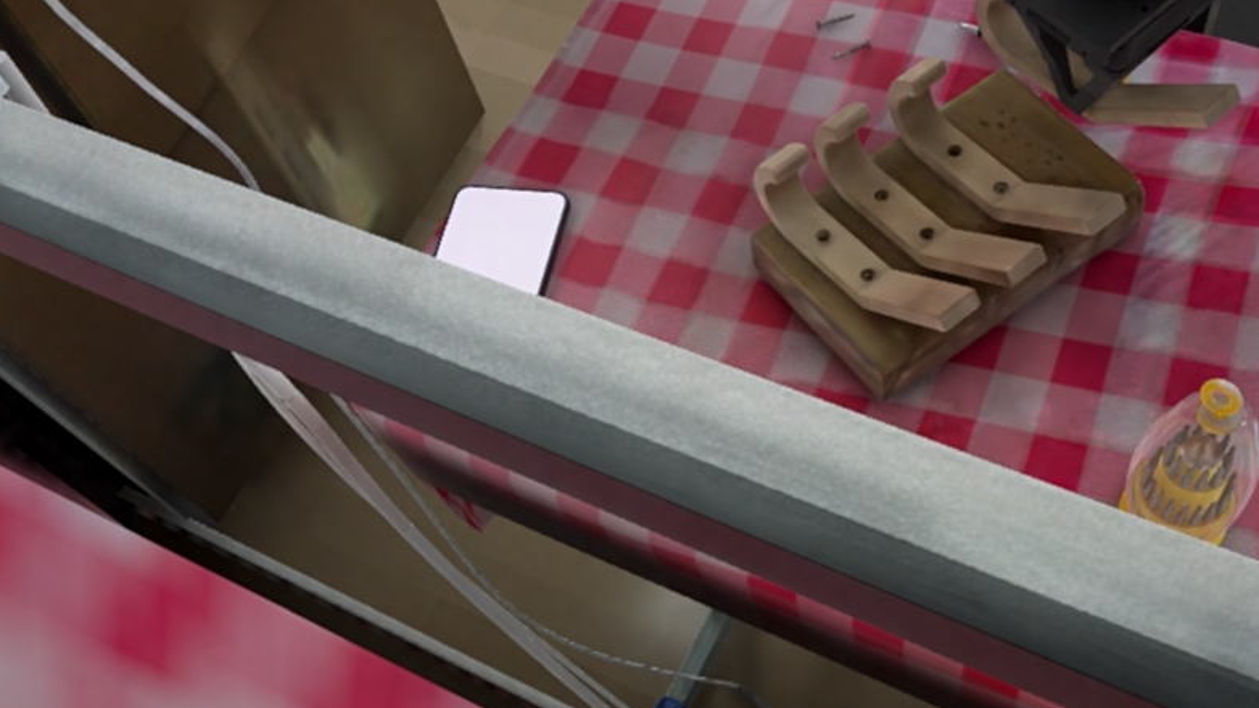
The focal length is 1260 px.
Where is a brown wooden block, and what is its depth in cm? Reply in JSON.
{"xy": [978, 246], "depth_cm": 66.0}
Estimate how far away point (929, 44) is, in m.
0.818
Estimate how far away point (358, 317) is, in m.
0.491
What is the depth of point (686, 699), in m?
1.409
